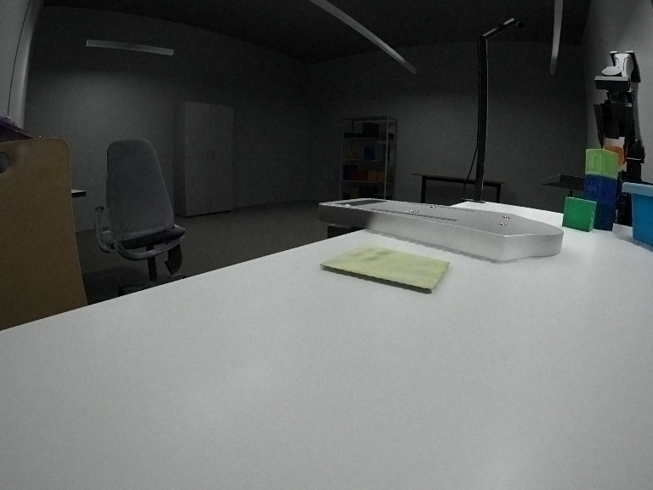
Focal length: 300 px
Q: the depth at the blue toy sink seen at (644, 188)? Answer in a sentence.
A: The distance from the camera to the blue toy sink seen at (644, 188) comes out to 29.3 cm.
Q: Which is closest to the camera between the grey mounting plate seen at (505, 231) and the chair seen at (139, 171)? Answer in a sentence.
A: When the grey mounting plate seen at (505, 231) and the chair seen at (139, 171) are compared by distance to the camera, the closer is the grey mounting plate.
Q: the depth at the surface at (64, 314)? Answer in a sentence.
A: Judging by eye, the surface at (64, 314) is 10.5 cm from the camera.
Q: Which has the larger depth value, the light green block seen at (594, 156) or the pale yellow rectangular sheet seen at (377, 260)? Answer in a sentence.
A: Between the light green block seen at (594, 156) and the pale yellow rectangular sheet seen at (377, 260), the greater distance from the camera belongs to the light green block.
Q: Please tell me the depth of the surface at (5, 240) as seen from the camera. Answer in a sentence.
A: The depth of the surface at (5, 240) is 25.0 cm.
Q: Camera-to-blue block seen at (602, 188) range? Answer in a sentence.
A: The distance from the camera to the blue block seen at (602, 188) comes out to 40.8 cm.
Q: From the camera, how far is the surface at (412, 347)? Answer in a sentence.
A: Along the camera's viewing axis, the surface at (412, 347) is 10.4 cm out.
